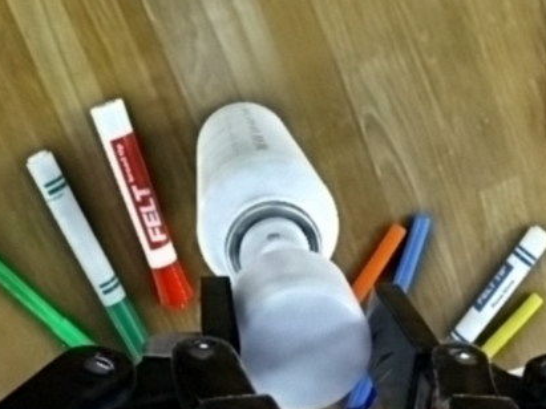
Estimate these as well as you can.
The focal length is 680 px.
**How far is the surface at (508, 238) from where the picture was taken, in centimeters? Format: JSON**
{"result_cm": 39.9}

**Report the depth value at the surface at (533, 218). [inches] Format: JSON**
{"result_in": 15.6}

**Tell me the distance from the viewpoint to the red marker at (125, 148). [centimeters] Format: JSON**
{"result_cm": 34.3}

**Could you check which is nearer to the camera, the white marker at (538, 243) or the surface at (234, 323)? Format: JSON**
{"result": "surface at (234, 323)"}

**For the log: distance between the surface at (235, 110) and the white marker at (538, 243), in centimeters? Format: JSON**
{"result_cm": 19.6}

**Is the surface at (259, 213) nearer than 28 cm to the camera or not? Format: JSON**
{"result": true}

